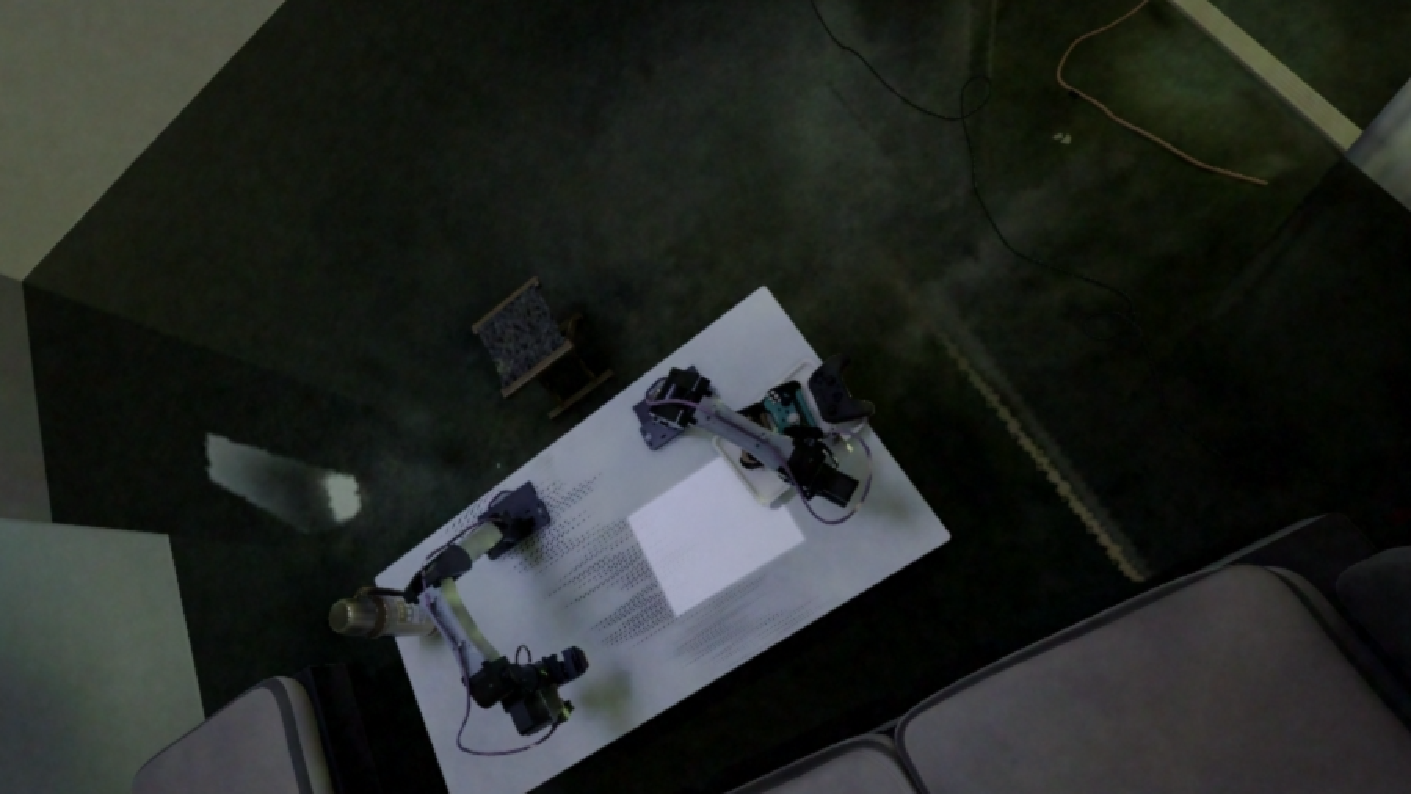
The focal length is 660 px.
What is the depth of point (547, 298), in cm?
237.6
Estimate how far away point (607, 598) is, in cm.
153.5
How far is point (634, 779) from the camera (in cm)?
191.8
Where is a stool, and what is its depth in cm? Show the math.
Position in the image: (518, 319)
Edges: (503, 301), (577, 403)
Size in the image = √((577 - 503)² + (403 - 301)²) = 126 px
Real size ≈ 40.1 cm
Depth = focal length × real size / size in the image = 660 × 40.1 / 126 = 210.0 cm
